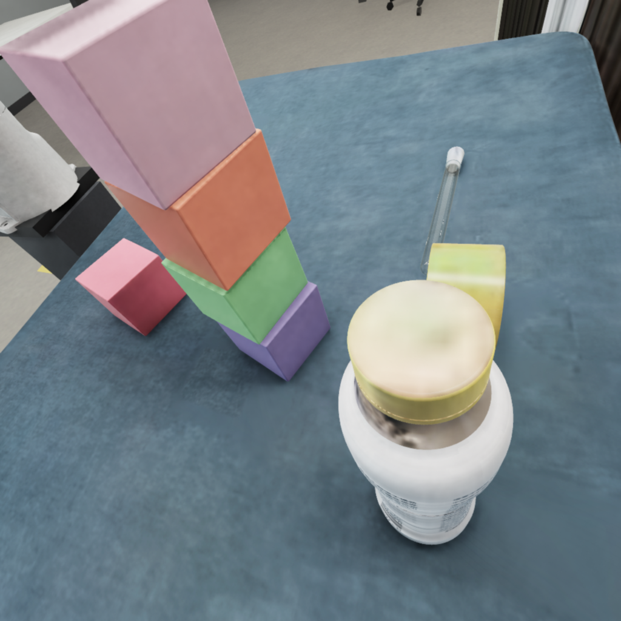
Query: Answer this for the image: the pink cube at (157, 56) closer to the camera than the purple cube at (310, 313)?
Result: Yes
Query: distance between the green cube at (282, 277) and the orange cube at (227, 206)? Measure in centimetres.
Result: About 8.5cm
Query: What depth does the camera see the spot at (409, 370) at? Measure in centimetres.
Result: About 9.4cm
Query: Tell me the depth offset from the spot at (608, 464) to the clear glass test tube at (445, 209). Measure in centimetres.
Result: About 15.6cm
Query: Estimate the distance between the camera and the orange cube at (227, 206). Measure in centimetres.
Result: About 20.6cm
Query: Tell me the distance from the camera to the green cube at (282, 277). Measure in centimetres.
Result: About 27.9cm
